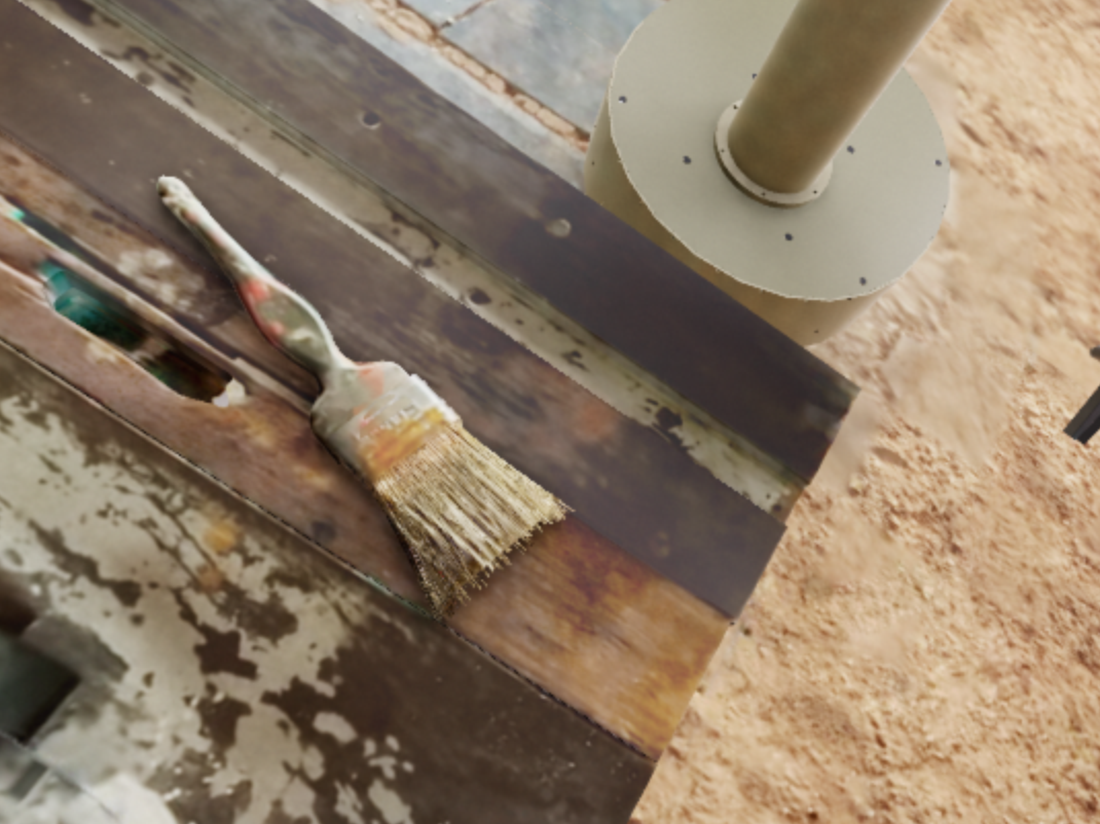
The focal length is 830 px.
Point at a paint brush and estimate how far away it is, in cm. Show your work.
Location: (399, 414)
Opposite edges: (164, 176), (495, 556)
Span in pixels = √((495 - 164)² + (556 - 176)²) = 504 px
True span ≈ 22.6 cm
Distance from the camera = focal length × true span / span in pixels = 830 × 22.6 / 504 = 37.2 cm
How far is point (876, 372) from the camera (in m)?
1.63
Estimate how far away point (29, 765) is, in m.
0.30
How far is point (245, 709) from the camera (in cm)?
32.5
